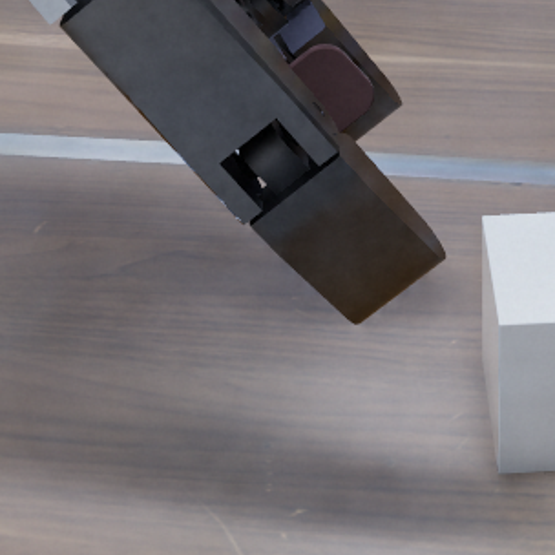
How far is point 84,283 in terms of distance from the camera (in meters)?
0.755

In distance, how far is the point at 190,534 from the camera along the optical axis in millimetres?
629

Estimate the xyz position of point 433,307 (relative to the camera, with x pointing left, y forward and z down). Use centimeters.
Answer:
(-6.1, 72.6, 1.2)

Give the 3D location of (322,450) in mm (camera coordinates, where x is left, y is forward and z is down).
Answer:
(-16, 660, 62)

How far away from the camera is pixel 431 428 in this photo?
2.184ft

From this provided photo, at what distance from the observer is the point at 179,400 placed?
0.689 m

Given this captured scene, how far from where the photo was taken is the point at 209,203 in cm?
79.8

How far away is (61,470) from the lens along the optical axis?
0.661 meters

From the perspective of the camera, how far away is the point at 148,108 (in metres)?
0.505

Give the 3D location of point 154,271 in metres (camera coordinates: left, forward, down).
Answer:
(0.050, 0.759, -0.003)

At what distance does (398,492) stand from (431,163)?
0.710 ft

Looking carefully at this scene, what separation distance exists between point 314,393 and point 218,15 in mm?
224

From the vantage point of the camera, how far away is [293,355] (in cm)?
70.7

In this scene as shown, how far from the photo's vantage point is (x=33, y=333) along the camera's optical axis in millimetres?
729
